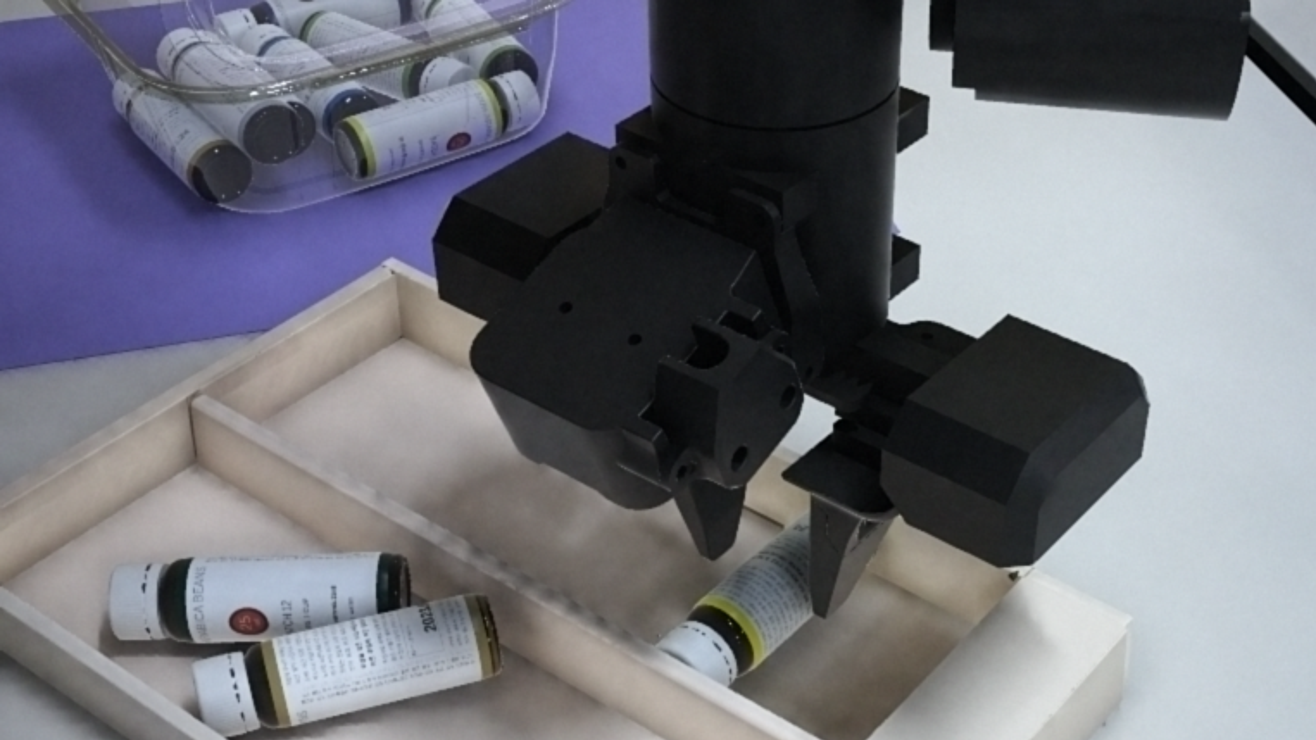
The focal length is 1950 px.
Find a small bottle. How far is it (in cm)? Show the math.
Pixel: (763, 611)
Edge pixels: (745, 562), (801, 624)
Span in the image = √((801 - 745)² + (624 - 562)²) = 84 px
Actual span ≈ 2.3 cm
Distance = focal length × actual span / span in the image = 1950 × 2.3 / 84 = 53.4 cm
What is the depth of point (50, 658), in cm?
51.5
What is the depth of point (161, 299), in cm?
67.1
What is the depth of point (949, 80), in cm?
81.7
